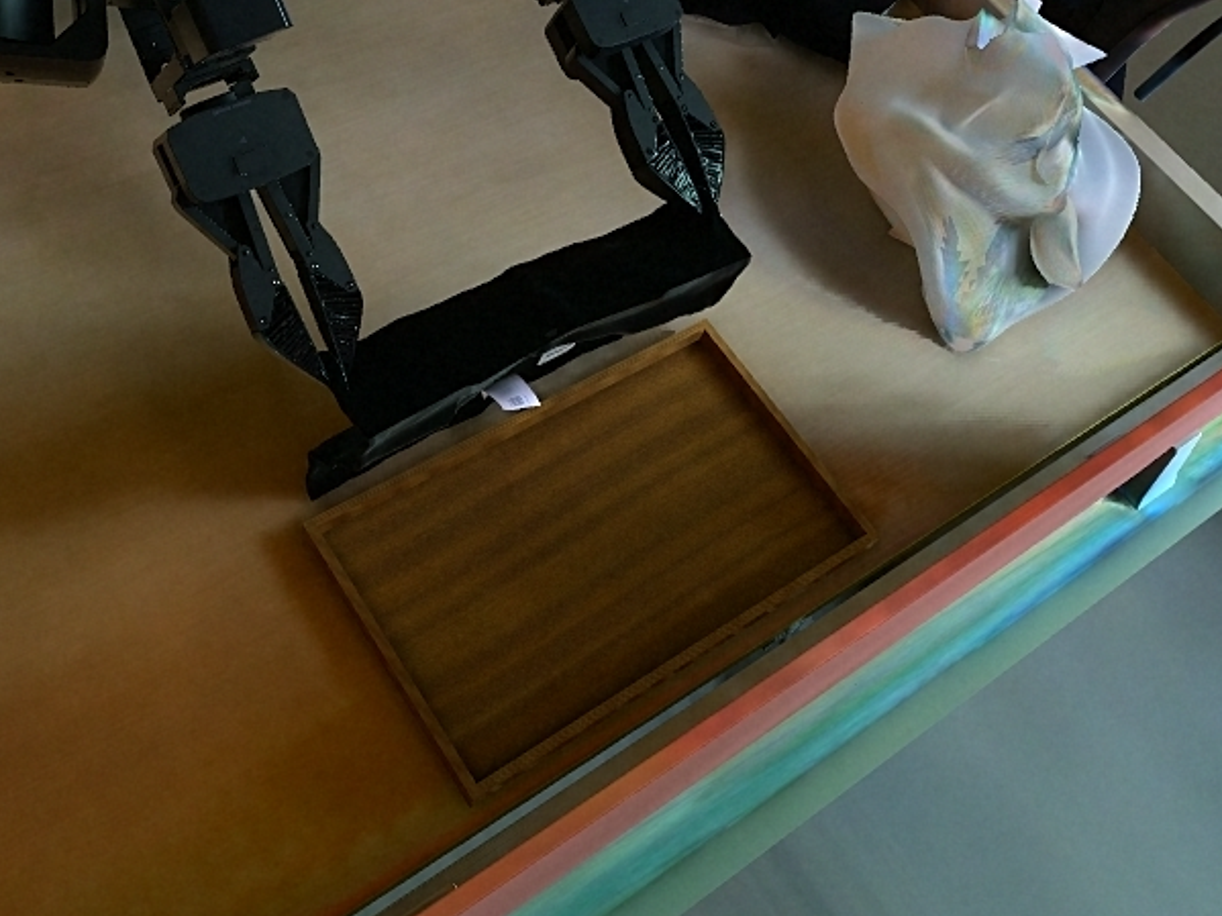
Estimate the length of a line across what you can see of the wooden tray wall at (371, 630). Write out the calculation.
Actual size ≈ 23.9 cm
Opposite edges: (306, 524), (477, 802)
Apparent size = √((477 − 306)² + (802 − 524)²) = 326 px
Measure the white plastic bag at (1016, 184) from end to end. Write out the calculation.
Actual size ≈ 28.1 cm
Opposite edges: (930, 16), (1072, 291)
Apparent size = √((1072 − 930)² + (291 − 16)²) = 309 px
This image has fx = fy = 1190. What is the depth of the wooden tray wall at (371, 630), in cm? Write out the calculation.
Distance from the camera = focal length × actual size ÷ apparent size = 1190 × 23.9 ÷ 326 = 87.2 cm
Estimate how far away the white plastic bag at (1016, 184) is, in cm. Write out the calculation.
Distance from the camera = focal length × actual size ÷ apparent size = 1190 × 28.1 ÷ 309 = 108.2 cm
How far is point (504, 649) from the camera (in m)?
0.886
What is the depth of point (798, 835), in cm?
161.5
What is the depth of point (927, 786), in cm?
167.7
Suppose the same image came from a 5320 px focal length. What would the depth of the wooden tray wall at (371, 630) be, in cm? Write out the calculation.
Distance from the camera = focal length × actual size ÷ apparent size = 5320 × 23.9 ÷ 326 = 390.0 cm
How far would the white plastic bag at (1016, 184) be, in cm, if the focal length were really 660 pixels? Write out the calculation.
Distance from the camera = focal length × actual size ÷ apparent size = 660 × 28.1 ÷ 309 = 60.0 cm
